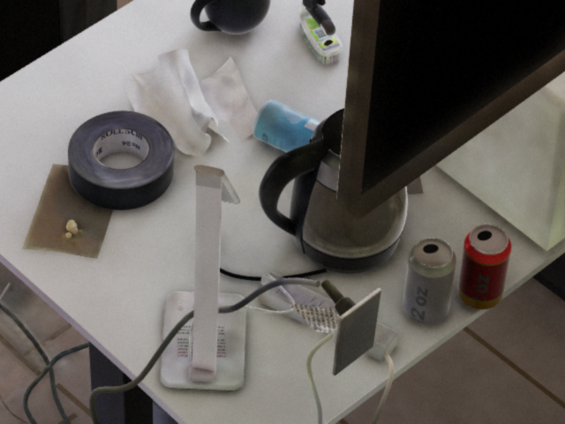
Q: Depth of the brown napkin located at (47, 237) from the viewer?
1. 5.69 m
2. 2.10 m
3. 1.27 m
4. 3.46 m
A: 4
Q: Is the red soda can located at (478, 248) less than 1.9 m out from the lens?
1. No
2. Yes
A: 1
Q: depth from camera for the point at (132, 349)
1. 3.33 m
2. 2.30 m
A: 1
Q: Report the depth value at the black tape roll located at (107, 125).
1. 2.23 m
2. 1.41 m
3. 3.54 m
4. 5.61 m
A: 3
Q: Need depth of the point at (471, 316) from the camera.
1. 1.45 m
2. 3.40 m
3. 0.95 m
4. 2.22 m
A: 2
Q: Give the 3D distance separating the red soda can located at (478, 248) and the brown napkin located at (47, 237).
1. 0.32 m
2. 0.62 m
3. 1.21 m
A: 2
